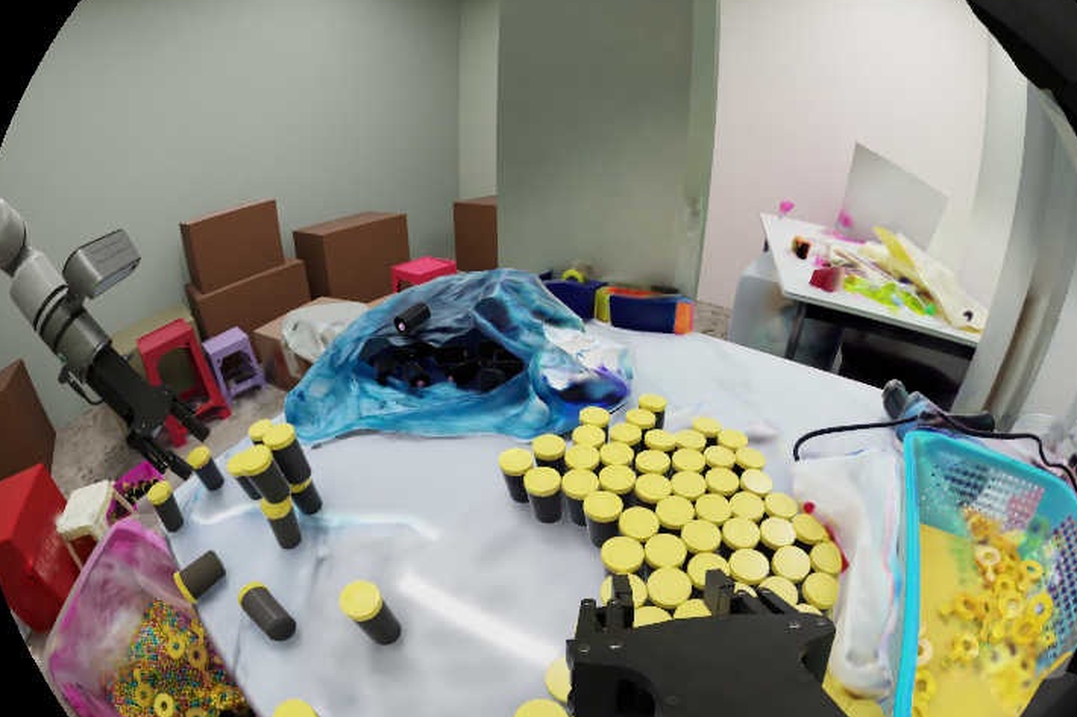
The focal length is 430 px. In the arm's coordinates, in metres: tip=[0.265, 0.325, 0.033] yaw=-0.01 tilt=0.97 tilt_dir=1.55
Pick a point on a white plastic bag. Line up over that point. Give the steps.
White plastic bag: at (853, 508)
Going straight down, the gripper lands at: (639, 660)
Gap right in the image ≈ 0.187 m
Gap up in the image ≈ 0.095 m
Image right, in the arm's axes = (cos(yaw), sin(yaw)) = (cos(-0.01), sin(-0.01)) = (1.000, -0.010)
Image up, in the arm's axes = (-sin(yaw), cos(yaw)) = (0.010, 1.000)
Move = gap right × image right + gap up × image up = 0.187 × (1.000, -0.010) + 0.095 × (0.010, 1.000) = (0.188, 0.093) m
Target = tip + move = (0.265, 0.325) + (0.188, 0.093) = (0.453, 0.418) m
Distance to move = √(0.188² + 0.093²) = 0.210 m
Lined up before moving (within 0.02 m)? 0.210 ≥ 0.02, so no
